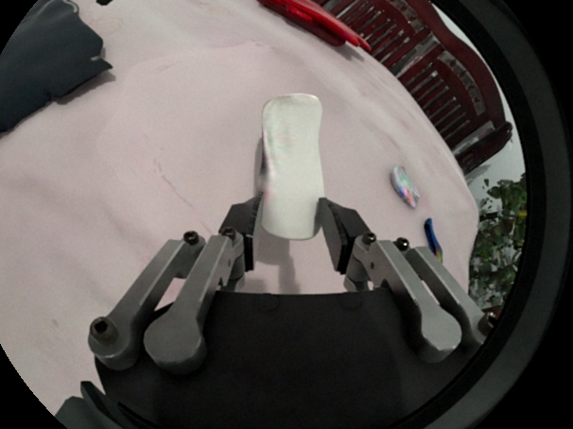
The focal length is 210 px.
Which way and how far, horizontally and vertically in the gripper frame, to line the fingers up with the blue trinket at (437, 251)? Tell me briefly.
Go 32.8 centimeters to the right and 17.6 centimeters down.
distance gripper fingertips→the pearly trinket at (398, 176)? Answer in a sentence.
Measured from the fingertips, the pearly trinket at (398, 176) is 30.4 centimeters away.
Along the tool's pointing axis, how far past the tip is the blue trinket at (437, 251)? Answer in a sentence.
For the fingertips to be even with the blue trinket at (437, 251), the arm must advance 15.9 centimeters.
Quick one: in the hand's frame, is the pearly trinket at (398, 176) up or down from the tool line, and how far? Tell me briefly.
It's 3.6 centimeters down.
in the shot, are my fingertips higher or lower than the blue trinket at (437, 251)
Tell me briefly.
In the shot, the fingertips appear higher than the blue trinket at (437, 251).
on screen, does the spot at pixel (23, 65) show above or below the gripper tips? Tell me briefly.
The spot at pixel (23, 65) appears above the gripper tips in the frame.
